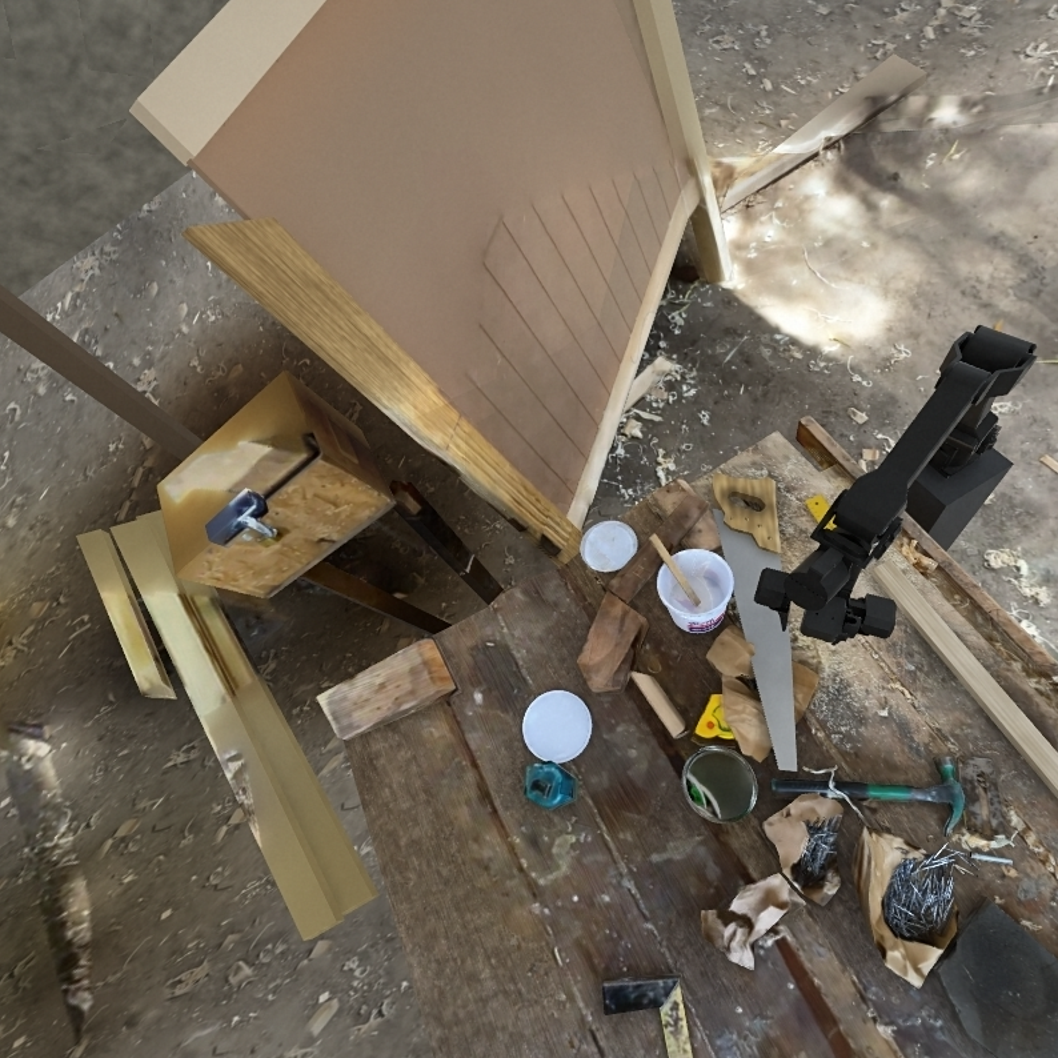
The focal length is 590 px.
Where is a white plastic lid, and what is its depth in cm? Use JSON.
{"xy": [616, 538], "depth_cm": 117.3}
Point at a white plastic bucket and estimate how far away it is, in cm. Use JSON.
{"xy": [712, 581], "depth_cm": 104.7}
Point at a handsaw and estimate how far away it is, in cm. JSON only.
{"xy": [772, 645], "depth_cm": 97.4}
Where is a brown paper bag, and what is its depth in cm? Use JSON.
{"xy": [902, 918], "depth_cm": 80.6}
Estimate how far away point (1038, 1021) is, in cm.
72.1
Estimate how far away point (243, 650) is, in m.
1.676
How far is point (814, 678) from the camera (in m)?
0.954
